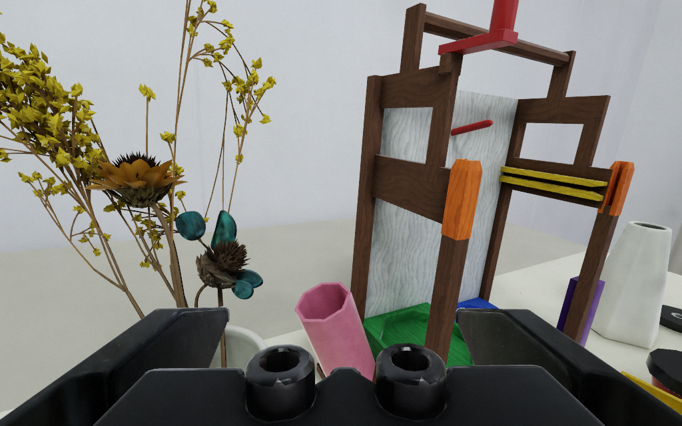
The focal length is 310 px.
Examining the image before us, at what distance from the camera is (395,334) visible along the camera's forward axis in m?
0.34

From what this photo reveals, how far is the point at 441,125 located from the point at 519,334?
0.17m

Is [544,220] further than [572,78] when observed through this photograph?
Yes

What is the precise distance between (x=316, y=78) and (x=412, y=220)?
19.44 inches

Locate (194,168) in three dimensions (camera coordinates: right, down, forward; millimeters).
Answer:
(-294, -89, 627)

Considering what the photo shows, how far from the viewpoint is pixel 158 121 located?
1.893ft

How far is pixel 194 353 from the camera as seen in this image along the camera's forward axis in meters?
0.08

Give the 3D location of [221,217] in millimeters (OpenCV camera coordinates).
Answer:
(-54, 2, 142)

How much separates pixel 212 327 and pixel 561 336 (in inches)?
3.40

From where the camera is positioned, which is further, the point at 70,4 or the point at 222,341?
the point at 70,4

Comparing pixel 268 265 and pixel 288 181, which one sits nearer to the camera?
pixel 268 265

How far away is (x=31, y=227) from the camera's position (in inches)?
20.86

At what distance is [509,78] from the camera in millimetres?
1002

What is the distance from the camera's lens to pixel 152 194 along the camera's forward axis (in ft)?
0.42

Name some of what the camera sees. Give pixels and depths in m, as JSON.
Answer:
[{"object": "flower bouquet", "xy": [132, 178], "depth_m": 0.125}, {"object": "carrier", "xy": [434, 136], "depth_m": 0.217}, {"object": "white vase", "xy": [642, 257], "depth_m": 0.369}]

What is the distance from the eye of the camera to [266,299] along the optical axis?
42.9 centimetres

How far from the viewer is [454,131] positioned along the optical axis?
0.33m

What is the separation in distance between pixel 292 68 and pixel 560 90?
0.51 metres
